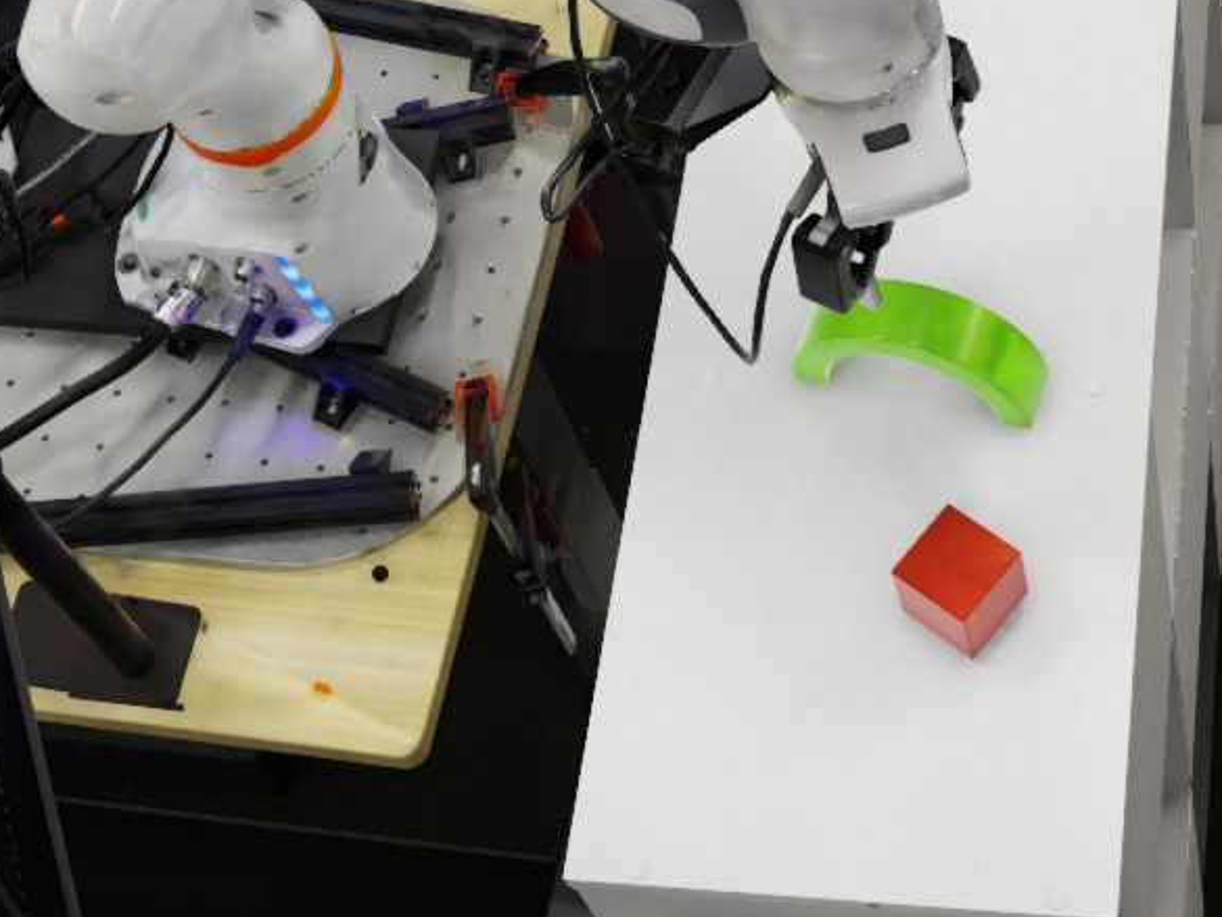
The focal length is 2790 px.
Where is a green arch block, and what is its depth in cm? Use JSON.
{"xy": [955, 349], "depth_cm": 155.6}
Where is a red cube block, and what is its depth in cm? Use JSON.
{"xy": [941, 567], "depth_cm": 150.0}
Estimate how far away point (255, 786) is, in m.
2.38
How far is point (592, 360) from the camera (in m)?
2.74
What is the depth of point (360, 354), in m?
1.86
